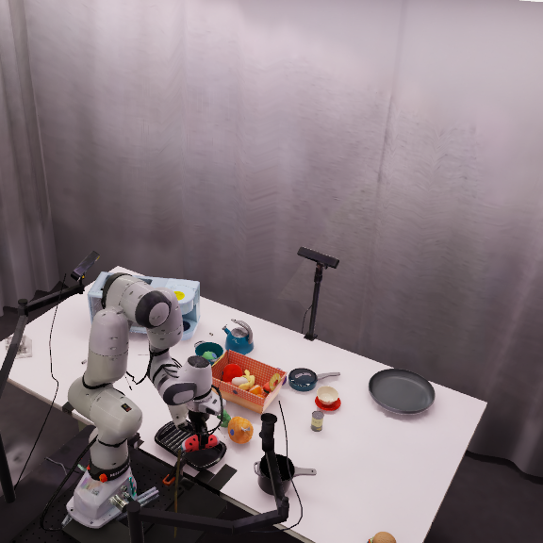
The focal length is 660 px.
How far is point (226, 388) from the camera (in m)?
2.47
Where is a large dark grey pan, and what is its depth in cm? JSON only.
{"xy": [405, 388], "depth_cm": 255.5}
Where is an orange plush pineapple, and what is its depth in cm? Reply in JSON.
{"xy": [236, 431], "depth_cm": 228.8}
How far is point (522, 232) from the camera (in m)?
2.66
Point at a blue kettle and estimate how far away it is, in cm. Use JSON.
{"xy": [245, 344], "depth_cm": 274.1}
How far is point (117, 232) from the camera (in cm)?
383.9
